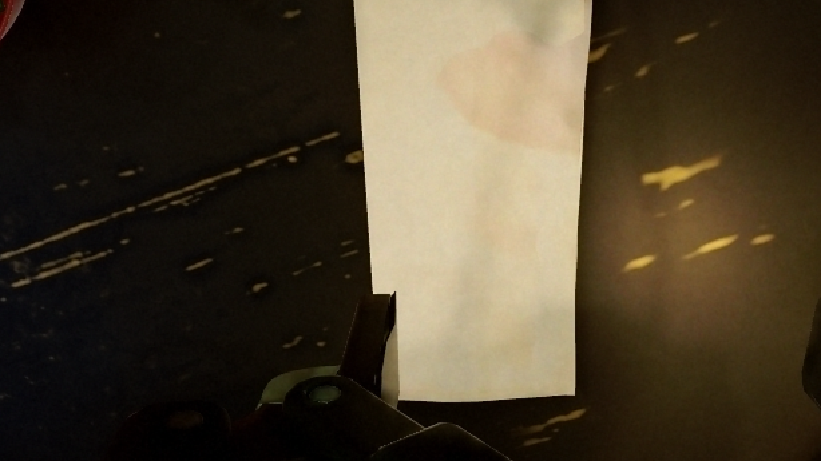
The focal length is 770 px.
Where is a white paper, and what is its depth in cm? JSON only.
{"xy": [447, 74], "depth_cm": 28.2}
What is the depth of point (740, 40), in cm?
28.4
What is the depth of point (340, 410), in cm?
10.6
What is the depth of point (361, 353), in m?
0.128
